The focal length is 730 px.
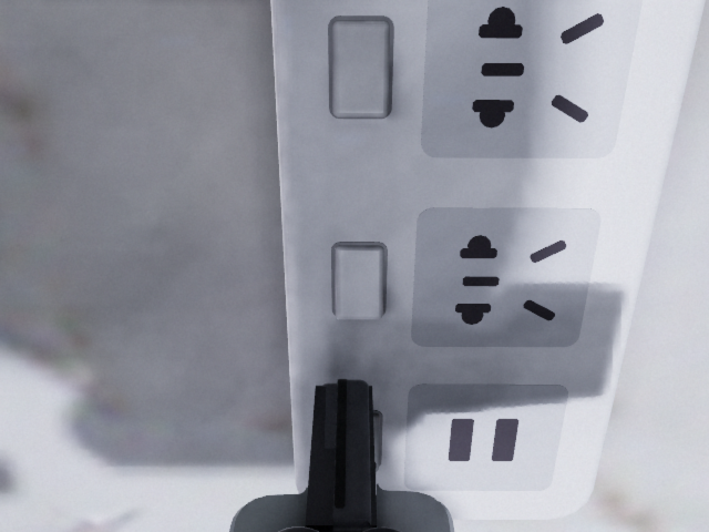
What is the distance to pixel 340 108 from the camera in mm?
125

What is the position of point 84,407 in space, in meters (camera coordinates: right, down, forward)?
(-0.074, 0.039, 0.201)

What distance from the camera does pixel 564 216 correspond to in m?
0.138

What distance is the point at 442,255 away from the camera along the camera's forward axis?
0.467 feet

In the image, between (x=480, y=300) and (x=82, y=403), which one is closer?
(x=480, y=300)

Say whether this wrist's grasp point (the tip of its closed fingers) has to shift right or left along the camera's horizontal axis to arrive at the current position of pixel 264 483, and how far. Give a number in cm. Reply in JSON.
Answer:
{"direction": "left", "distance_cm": 2.5}

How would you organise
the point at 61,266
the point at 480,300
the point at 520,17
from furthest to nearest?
the point at 61,266 → the point at 480,300 → the point at 520,17

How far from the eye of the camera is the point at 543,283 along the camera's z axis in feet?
0.477

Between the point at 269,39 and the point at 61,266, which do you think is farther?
the point at 61,266

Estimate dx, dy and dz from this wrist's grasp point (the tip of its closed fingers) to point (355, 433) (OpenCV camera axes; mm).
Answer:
(2, -1, -21)

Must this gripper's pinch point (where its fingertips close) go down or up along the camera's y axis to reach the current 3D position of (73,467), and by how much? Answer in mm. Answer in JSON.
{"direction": "down", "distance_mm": 27}

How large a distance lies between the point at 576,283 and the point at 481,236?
0.074 ft

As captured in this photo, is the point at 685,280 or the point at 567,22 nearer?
the point at 567,22

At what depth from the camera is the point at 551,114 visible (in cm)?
12.8

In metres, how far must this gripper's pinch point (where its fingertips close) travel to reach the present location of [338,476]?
0.030

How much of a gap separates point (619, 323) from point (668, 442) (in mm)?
77

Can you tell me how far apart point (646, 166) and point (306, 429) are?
9.0 centimetres

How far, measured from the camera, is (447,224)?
0.139 meters

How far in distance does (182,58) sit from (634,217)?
0.097 m

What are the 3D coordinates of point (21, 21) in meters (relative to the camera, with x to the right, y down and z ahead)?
(-0.069, -0.050, 0.151)

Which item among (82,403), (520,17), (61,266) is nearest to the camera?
(520,17)

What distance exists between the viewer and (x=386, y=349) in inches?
6.05

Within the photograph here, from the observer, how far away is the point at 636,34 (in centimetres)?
12.2

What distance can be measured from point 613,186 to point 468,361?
0.154 feet

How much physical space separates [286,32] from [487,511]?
0.398ft

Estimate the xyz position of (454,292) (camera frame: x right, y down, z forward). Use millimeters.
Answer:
(20, 5, 146)

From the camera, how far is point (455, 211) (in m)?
0.138
